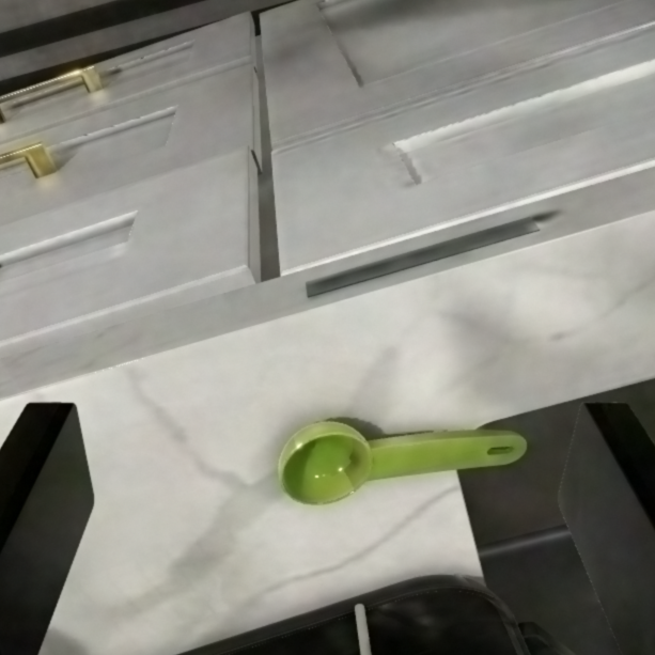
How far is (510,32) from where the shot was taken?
0.592m

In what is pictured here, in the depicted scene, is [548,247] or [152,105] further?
[152,105]

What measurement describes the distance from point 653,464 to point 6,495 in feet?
0.280

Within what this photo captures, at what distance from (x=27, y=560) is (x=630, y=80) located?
1.486 feet

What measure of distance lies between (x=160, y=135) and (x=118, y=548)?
0.397 metres

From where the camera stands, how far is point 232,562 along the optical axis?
0.366 meters

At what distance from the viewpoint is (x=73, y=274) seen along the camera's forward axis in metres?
0.399

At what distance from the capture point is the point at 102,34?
108.3cm

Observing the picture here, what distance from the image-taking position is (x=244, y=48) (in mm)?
770

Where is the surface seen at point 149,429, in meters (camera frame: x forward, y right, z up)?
(0.314, -0.079, -0.045)

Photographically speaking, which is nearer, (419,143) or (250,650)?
(250,650)

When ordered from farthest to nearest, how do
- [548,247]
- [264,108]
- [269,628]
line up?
[264,108], [269,628], [548,247]

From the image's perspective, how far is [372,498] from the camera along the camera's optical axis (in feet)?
1.147

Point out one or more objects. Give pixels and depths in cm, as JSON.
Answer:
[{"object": "green scoop", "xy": [338, 459], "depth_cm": 33.0}]

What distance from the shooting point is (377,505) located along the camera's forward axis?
1.157 ft

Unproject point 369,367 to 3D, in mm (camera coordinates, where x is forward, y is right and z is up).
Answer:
(307, 18, -17)

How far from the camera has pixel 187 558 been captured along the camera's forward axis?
0.361 meters

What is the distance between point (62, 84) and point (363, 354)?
0.785 metres
